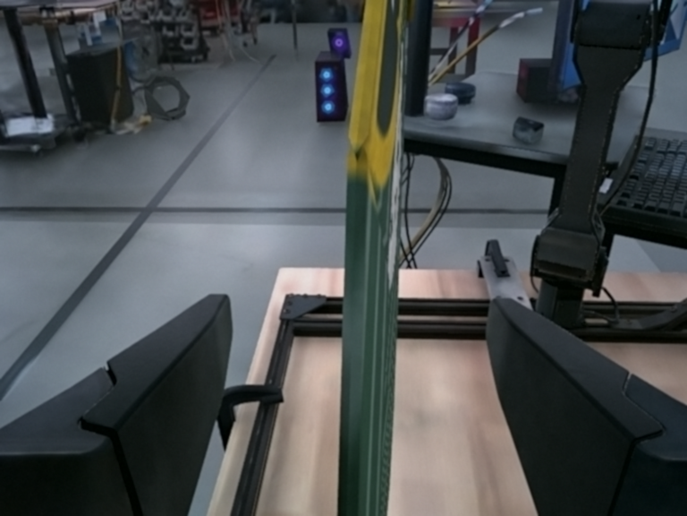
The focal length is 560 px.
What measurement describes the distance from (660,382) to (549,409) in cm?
70.0

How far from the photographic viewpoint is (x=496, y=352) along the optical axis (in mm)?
110

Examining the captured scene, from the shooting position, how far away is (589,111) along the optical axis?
612 millimetres

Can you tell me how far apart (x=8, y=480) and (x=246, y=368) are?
80.47 inches

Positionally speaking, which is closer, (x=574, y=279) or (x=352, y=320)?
(x=352, y=320)

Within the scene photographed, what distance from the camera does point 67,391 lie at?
0.254ft

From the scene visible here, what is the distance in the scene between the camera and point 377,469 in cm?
14.6

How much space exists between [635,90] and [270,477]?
1.257m

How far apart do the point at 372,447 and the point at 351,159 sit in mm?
68

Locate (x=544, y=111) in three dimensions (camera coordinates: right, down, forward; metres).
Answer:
(0.428, -0.312, 1.202)

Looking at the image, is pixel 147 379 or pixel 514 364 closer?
pixel 147 379

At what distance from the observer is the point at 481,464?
582mm

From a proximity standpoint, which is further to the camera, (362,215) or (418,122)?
(418,122)

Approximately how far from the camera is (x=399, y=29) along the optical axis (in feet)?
0.682

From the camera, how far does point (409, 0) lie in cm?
30.4

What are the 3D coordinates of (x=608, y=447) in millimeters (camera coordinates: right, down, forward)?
(34, 25, 73)

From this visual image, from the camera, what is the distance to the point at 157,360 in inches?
3.37
